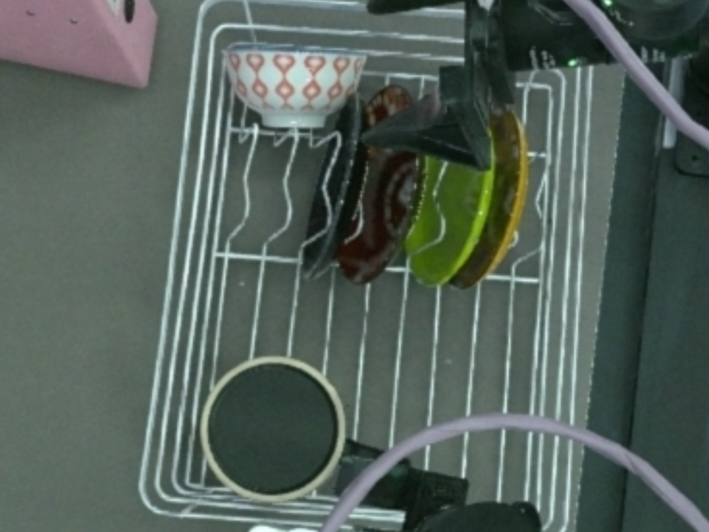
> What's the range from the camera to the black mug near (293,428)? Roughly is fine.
28 in.
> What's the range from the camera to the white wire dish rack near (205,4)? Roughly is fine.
32 in.
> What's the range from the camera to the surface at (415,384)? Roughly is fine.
33 in.
